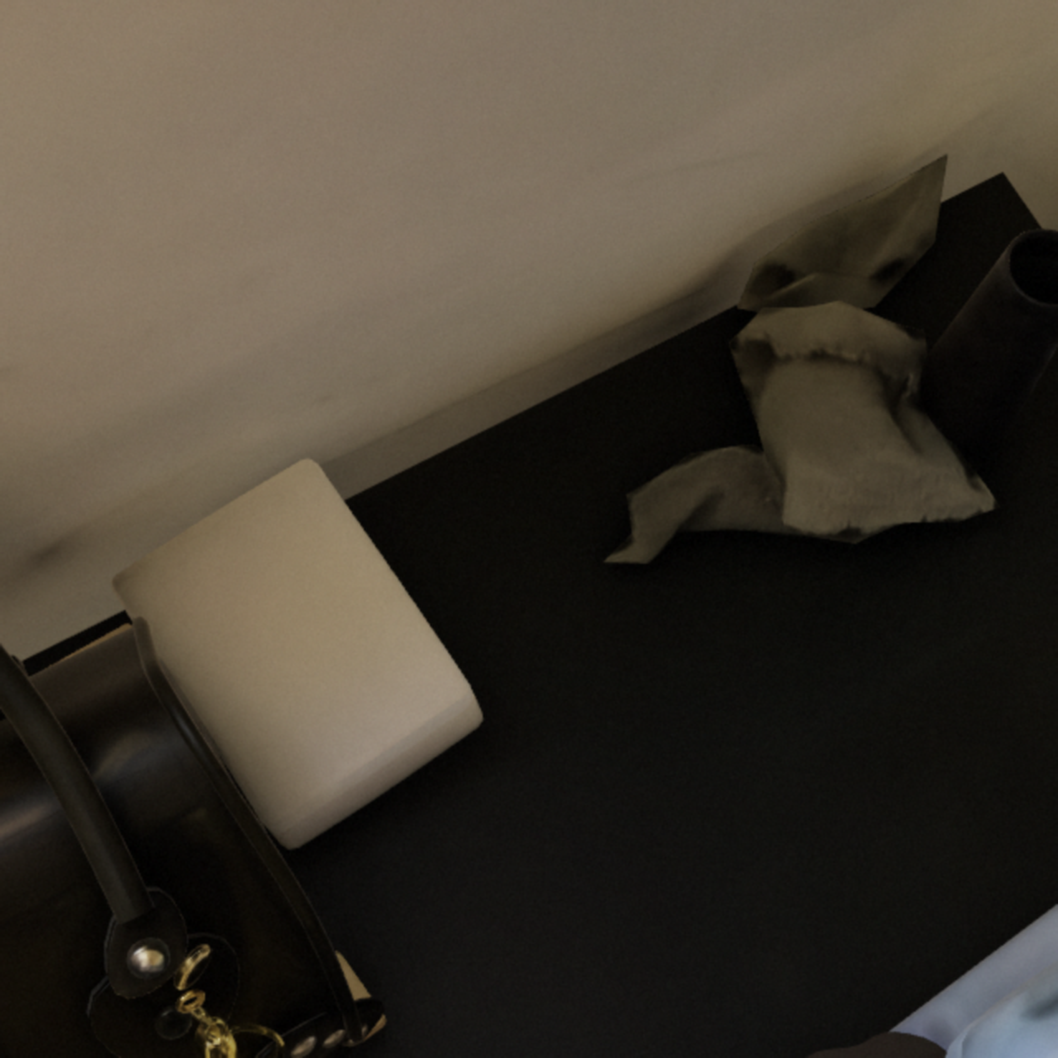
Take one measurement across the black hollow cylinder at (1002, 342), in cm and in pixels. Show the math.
True span ≈ 4.2 cm
Endpoints: (955, 316), (1046, 368)
Span in pixels = sqrt((1046 - 955)^2 + (368 - 316)^2) = 105 px
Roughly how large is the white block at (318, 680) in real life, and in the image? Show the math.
True span ≈ 13.0 cm
Endpoints: (211, 514), (388, 788)
Span in pixels = sqrt((388 - 211)^2 + (788 - 514)^2) = 326 px
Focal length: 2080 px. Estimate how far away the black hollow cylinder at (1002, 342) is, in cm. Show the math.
Distance = focal length * true span / span in pixels = 2080 * 4.2 / 105 = 83.2 cm
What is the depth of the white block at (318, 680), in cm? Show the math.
Distance = focal length * true span / span in pixels = 2080 * 13.0 / 326 = 82.9 cm
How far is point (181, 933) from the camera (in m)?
0.661
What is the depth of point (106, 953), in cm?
65.6
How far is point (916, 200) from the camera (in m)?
0.957
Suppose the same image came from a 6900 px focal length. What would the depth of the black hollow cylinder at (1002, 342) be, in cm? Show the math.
Distance = focal length * true span / span in pixels = 6900 * 4.2 / 105 = 276.0 cm
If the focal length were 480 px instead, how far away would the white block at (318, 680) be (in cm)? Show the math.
Distance = focal length * true span / span in pixels = 480 * 13.0 / 326 = 19.1 cm
